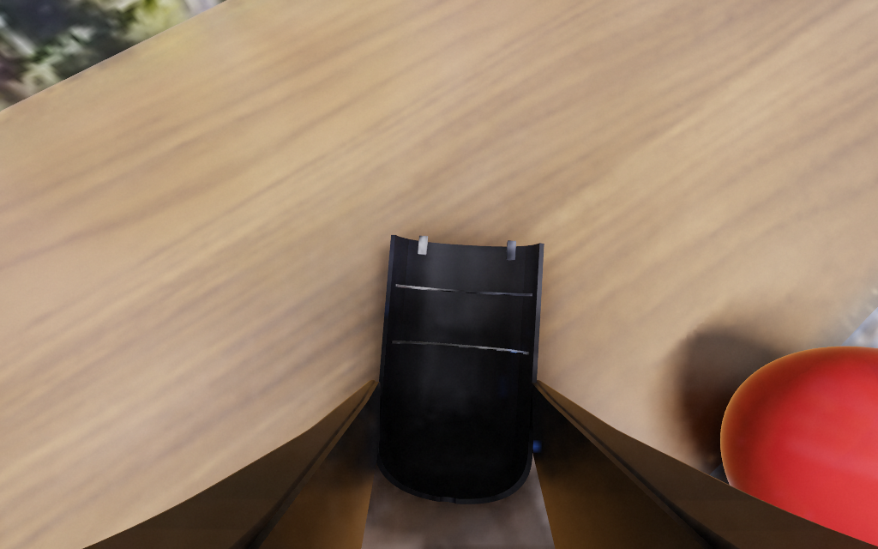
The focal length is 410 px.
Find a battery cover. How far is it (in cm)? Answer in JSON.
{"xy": [479, 304], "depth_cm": 11.9}
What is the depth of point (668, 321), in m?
0.138
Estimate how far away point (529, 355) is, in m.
0.109
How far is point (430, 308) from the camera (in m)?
0.120
